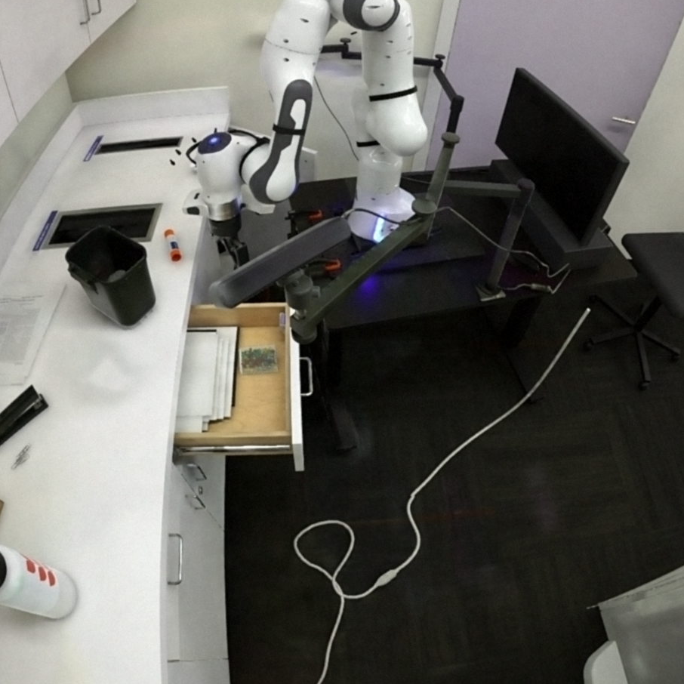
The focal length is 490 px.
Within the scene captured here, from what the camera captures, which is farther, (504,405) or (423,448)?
(504,405)

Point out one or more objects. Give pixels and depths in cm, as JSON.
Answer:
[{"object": "white water bottle", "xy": [23, 576], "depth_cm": 55.9}, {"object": "black landfill bin", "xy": [102, 248], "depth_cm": 105.0}]

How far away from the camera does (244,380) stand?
3.844 feet

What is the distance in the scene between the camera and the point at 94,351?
1.01m

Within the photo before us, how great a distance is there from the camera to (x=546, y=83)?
62.31 inches

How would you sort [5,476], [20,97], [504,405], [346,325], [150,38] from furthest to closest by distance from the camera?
[504,405] > [150,38] > [346,325] > [5,476] > [20,97]

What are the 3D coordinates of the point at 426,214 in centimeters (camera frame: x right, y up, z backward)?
(12.1, 18.5, -68.1)

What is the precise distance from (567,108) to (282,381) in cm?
108.6

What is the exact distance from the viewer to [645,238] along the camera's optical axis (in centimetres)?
182.6

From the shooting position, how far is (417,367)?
6.775 ft

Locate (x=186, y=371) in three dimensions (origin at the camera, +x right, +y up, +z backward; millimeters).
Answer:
(-377, -72, -1142)

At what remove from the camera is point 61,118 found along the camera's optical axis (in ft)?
4.78

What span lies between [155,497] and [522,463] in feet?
4.78

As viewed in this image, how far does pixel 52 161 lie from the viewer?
1.39m

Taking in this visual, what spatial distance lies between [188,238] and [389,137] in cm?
58.9

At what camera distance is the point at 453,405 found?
6.439 ft

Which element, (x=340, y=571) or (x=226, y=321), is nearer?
(x=226, y=321)

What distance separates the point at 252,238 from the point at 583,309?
5.517 feet
